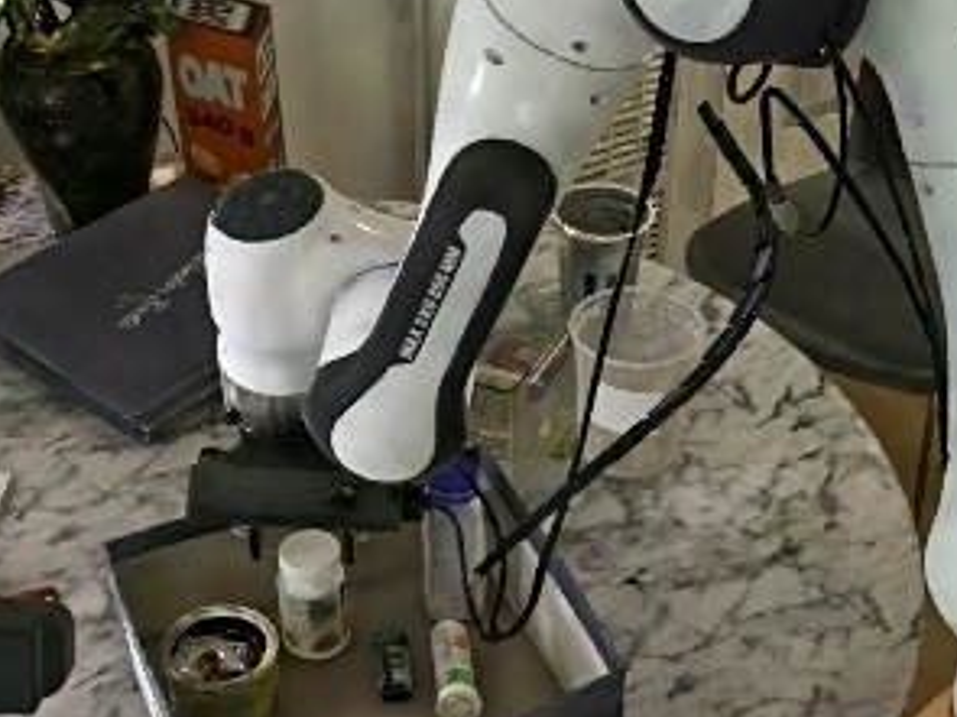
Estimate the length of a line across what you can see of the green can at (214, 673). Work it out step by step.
True size ~ 8.0 cm
Opposite edges: (169, 676), (278, 669)
Size in pixels = sqrt((278 - 169)**2 + (676 - 669)**2) = 109 px
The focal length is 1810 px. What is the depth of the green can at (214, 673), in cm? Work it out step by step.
Depth = focal length * true size / size in pixels = 1810 * 8.0 / 109 = 132.8 cm
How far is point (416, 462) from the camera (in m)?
1.083
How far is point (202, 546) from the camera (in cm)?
139.9
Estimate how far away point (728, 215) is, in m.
2.473
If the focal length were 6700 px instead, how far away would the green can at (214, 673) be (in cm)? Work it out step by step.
Depth = focal length * true size / size in pixels = 6700 * 8.0 / 109 = 491.7 cm
